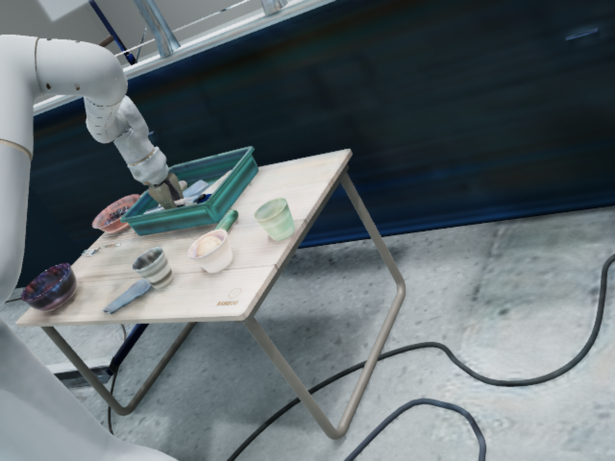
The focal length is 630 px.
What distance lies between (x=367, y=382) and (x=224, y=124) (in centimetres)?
93.5

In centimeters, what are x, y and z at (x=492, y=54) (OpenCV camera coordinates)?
(45.0, -42.9, 153.0)

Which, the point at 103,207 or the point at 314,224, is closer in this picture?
the point at 314,224

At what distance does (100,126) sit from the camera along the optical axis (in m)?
1.418

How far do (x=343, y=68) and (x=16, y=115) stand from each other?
0.907m

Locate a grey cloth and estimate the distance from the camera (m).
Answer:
(110,309), 1.421 m

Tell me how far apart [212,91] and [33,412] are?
1112mm

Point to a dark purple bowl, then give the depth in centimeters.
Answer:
(37, 291), 162.9 centimeters

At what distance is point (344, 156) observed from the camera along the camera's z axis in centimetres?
155.1

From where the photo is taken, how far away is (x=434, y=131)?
1721 mm

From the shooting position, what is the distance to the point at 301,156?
6.397 feet

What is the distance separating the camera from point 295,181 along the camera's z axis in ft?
5.123

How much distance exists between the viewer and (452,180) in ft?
5.905

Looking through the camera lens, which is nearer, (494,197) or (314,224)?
(494,197)

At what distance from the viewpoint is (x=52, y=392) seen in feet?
3.820

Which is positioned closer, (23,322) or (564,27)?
(564,27)

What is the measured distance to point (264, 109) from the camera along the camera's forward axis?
1891 millimetres

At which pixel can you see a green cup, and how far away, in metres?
(276,209), 1.367 metres

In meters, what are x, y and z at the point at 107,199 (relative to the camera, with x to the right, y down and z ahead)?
(-0.777, -0.121, 2.440)

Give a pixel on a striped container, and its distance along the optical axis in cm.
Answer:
(160, 279), 138.9 cm

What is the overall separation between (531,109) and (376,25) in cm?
44.5
